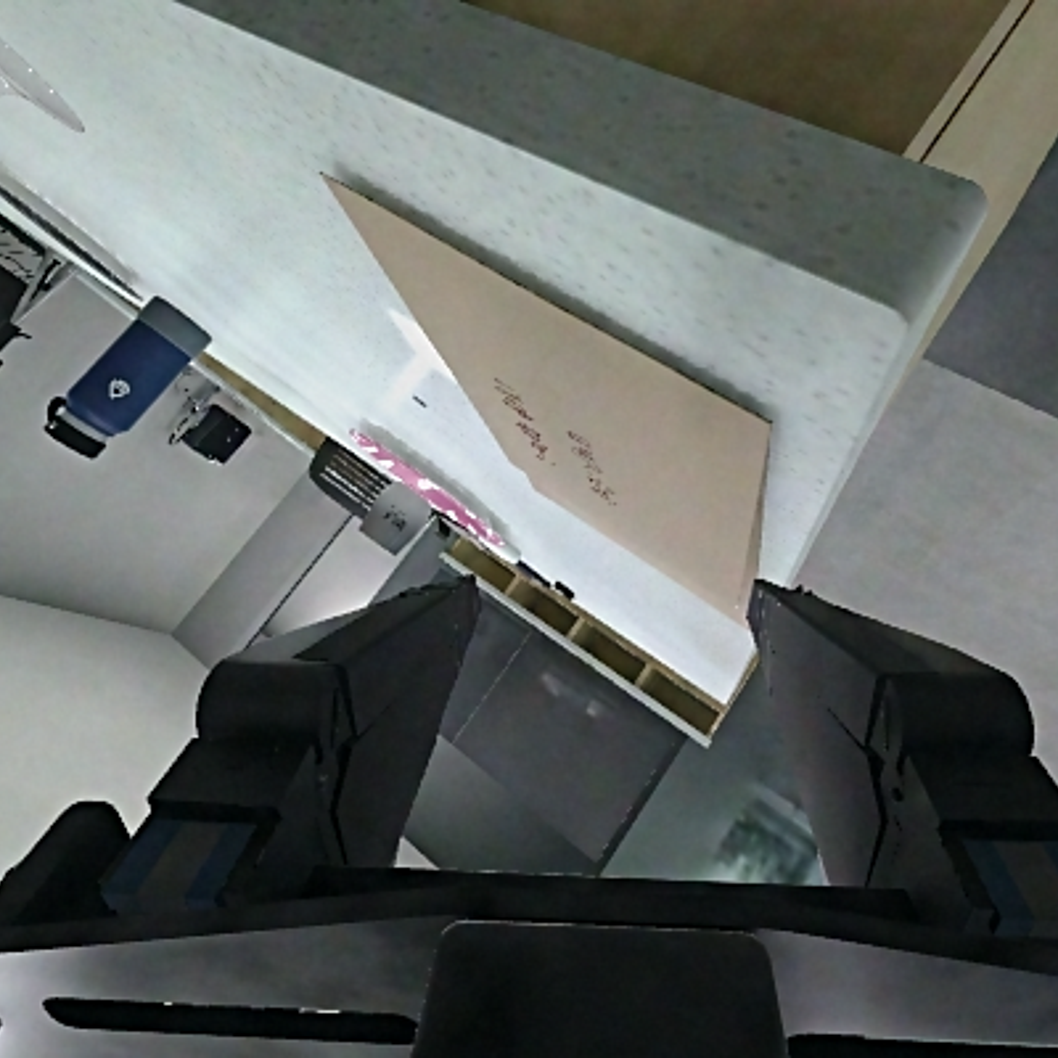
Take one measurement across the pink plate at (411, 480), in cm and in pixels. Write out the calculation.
True size ≈ 19.1 cm
Opposite edges: (357, 431), (499, 537)
Size in the image = sqrt((499 - 357)^2 + (537 - 431)^2) = 177 px
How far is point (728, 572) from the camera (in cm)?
31.7
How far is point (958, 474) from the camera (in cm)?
177.4
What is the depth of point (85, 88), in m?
0.31
